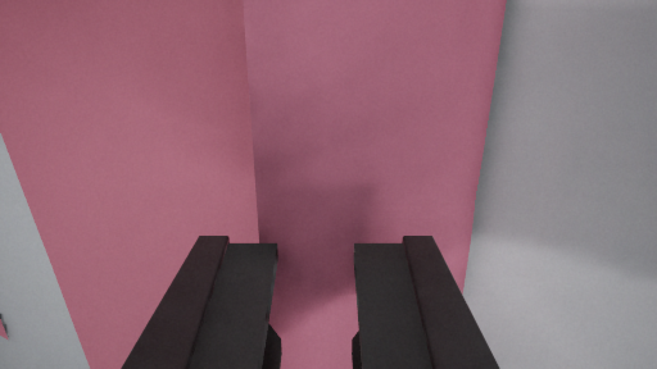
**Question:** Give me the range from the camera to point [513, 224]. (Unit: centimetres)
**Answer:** 12.3 centimetres

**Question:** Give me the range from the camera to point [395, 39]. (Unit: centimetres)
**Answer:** 8.8 centimetres

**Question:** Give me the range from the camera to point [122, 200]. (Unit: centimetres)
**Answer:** 18.5 centimetres

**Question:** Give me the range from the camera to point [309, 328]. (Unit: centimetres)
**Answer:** 10.7 centimetres

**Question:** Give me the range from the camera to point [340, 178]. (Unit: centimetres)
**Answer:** 9.5 centimetres

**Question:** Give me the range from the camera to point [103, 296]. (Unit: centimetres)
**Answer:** 22.3 centimetres

